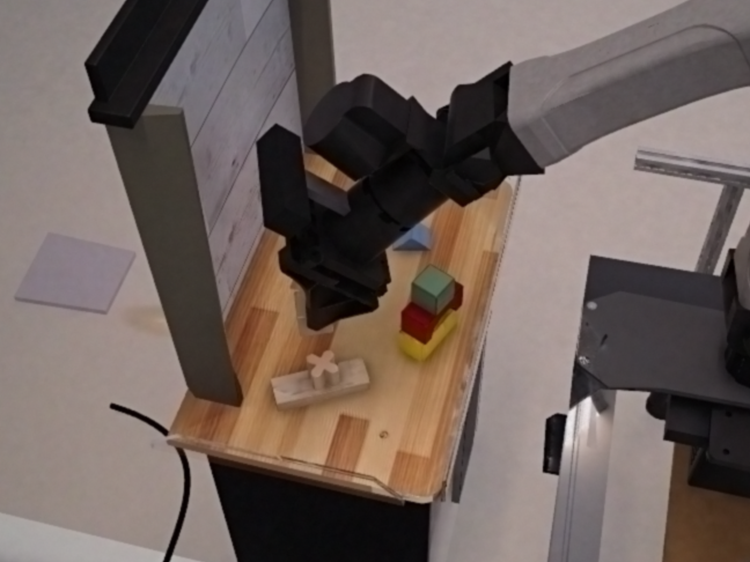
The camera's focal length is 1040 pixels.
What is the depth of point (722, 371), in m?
0.955
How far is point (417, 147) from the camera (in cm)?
75.8
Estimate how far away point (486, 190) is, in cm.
75.9
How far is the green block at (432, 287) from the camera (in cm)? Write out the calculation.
Actual span ~ 3.9 cm
Opposite edges: (421, 307), (443, 271)
Span in the image = sqrt((443 - 421)**2 + (307 - 271)**2) = 42 px
Distance = focal length * actual span / span in the image = 1040 * 3.9 / 42 = 96.6 cm
